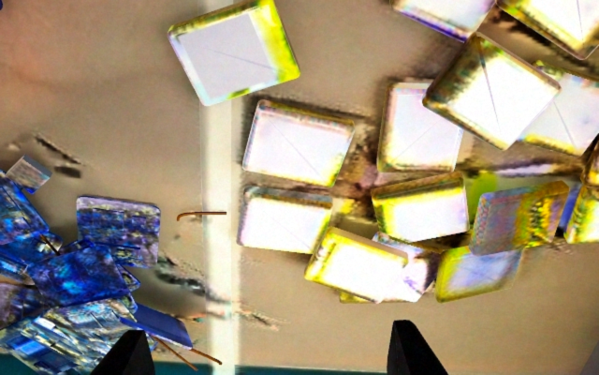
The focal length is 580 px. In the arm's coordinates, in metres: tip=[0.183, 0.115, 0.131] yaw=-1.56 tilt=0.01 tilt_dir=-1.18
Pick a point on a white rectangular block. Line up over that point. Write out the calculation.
White rectangular block: pixel (301, 158)
Where the gripper would land: (278, 85)
Error right in the image ≈ 0.008 m
Error up in the image ≈ -0.024 m
Image right, in the arm's axes = (cos(yaw), sin(yaw)) = (cos(-1.56), sin(-1.56)) = (0.011, -1.000)
Image up, in the arm's axes = (-sin(yaw), cos(yaw)) = (1.000, 0.011)
Move = error right * image right + error up * image up = 0.008 * (0.011, -1.000) + (-0.024) * (1.000, 0.011) = (-0.024, -0.008) m
Goal = tip + move = (0.183, 0.115) + (-0.024, -0.008) = (0.159, 0.107) m
Distance to move = sqrt((-0.024)^2 + (-0.008)^2) = 0.025 m
Lined up already (within 0.02 m)? 0.025 >= 0.02, so no
